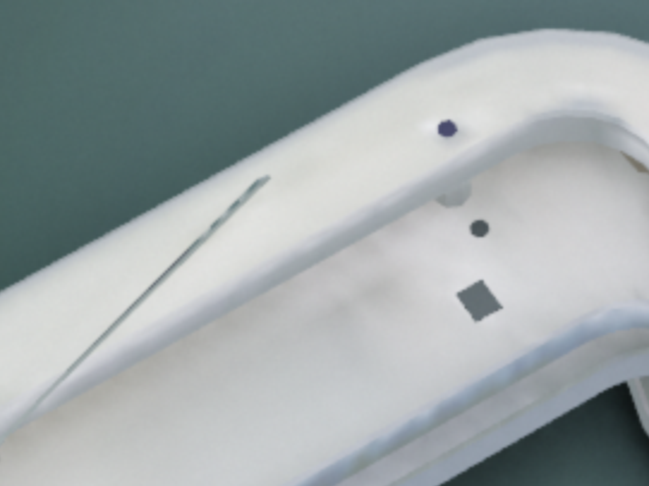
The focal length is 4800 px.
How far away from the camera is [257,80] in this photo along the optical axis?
0.446 metres

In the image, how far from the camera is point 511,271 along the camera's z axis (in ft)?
1.301

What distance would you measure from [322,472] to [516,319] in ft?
0.068

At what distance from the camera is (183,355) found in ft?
1.294

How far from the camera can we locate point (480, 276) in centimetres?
39.6

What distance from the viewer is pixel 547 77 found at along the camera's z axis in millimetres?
394

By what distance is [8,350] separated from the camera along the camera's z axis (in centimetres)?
38.4

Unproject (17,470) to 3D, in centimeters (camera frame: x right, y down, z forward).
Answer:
(-2.5, 1.8, 39.0)

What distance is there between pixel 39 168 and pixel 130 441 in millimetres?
58

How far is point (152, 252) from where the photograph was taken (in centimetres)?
38.8

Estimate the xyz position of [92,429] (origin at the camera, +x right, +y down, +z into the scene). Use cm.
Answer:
(-1.9, 1.5, 39.2)

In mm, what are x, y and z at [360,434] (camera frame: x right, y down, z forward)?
(3, 16, 390)

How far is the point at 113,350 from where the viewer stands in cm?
38.4

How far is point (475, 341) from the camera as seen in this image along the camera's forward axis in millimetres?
393
